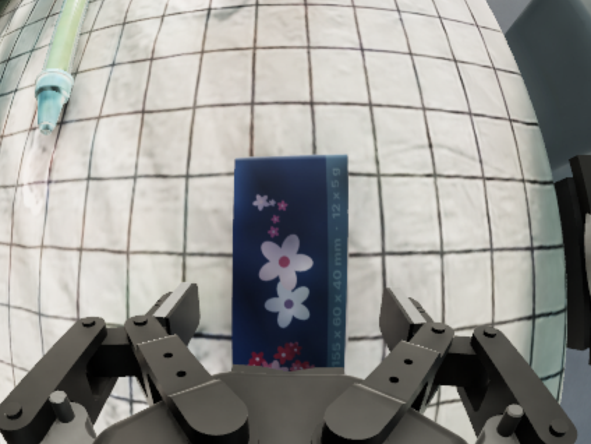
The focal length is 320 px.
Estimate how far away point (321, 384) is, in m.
0.07
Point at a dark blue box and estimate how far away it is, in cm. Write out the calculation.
Location: (305, 256)
Edges: (232, 263), (348, 263)
Apparent size = 348 - 232 = 116 px
Actual size ~ 5.1 cm
Depth = focal length * actual size / apparent size = 320 * 5.1 / 116 = 14.1 cm
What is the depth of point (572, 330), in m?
0.17
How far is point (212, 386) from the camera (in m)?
0.06
